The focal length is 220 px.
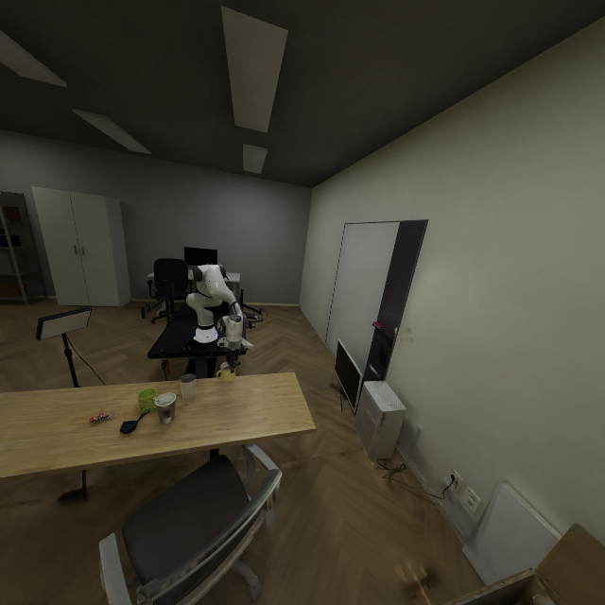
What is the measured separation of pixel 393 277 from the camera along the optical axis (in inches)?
79.04

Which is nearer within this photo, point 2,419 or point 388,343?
point 2,419

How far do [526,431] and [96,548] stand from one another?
7.441ft

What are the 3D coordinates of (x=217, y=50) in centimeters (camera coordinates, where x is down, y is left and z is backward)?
(-149.3, 50.2, -128.1)

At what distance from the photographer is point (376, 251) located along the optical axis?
2.281m

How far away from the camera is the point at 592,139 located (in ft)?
2.920

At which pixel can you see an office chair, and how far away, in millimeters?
(195, 543), 870 millimeters

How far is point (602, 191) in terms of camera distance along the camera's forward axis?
85.9cm

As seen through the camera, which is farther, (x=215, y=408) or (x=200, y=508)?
(x=215, y=408)

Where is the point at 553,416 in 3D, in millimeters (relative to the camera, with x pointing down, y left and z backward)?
(511, -1127, -970)

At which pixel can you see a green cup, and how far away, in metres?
[148,395], 1.220 metres

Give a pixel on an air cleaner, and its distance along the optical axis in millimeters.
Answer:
[379, 433], 1682 millimeters

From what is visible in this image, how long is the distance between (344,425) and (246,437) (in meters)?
1.290

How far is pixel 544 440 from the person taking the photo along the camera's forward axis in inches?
39.26

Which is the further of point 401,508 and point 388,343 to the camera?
point 388,343

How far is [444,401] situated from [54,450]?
211.9 centimetres

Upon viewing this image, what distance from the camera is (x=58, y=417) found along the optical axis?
1.078 m

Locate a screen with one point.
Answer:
[352, 372]

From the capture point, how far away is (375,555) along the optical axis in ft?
4.037

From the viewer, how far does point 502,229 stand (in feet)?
3.899

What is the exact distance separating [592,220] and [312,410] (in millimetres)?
2228
